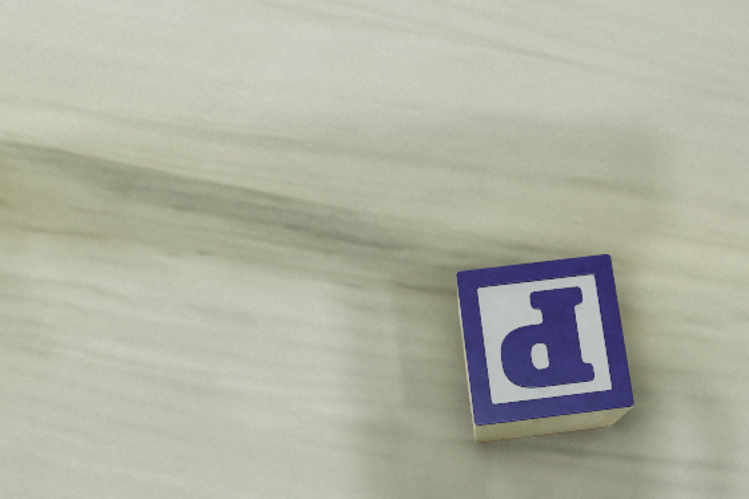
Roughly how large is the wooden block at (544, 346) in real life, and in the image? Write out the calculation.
Physical size ≈ 2.9 cm
Endpoints: (465, 357), (623, 337)
Apparent size = sqrt((623 - 465)^2 + (357 - 337)^2) = 159 px
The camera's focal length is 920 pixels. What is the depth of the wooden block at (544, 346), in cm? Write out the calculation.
Distance from the camera = focal length * physical size / apparent size = 920 * 2.9 / 159 = 16.8 cm
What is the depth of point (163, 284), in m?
0.20
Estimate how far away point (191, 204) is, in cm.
20.3
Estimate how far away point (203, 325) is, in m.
0.20
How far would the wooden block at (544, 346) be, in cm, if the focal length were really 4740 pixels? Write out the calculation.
Distance from the camera = focal length * physical size / apparent size = 4740 * 2.9 / 159 = 86.5 cm
